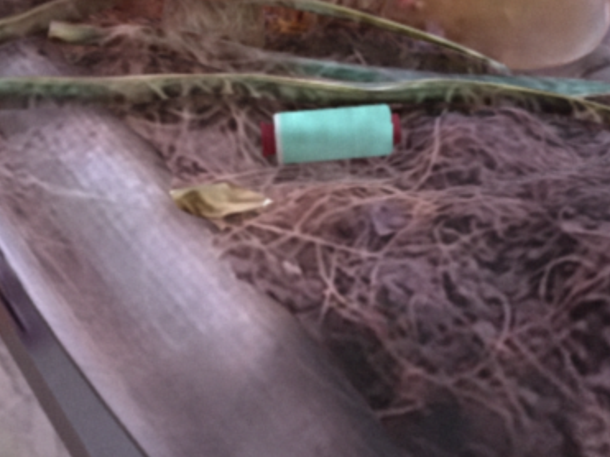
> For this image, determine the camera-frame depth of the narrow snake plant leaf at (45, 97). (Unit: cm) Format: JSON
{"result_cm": 34.1}
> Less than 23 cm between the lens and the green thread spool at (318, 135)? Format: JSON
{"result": false}
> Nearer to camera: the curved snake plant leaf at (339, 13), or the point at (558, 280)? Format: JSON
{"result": "point at (558, 280)"}
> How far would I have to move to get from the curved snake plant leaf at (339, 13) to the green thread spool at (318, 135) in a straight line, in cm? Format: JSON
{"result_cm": 8.7}
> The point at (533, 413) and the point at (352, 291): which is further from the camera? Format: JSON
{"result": "point at (352, 291)"}
